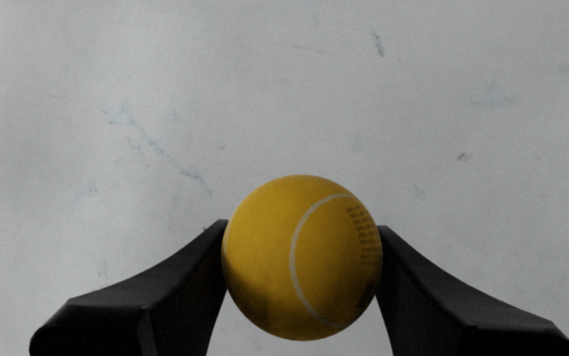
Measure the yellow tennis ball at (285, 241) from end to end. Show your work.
Actual size ≈ 5.2 cm
Edge pixels: (243, 199), (360, 315)
Size in pixels = sqrt((360 - 243)^2 + (315 - 199)^2) = 165 px
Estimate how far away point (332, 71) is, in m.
0.231
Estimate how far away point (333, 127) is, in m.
0.232
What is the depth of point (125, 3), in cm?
23.7
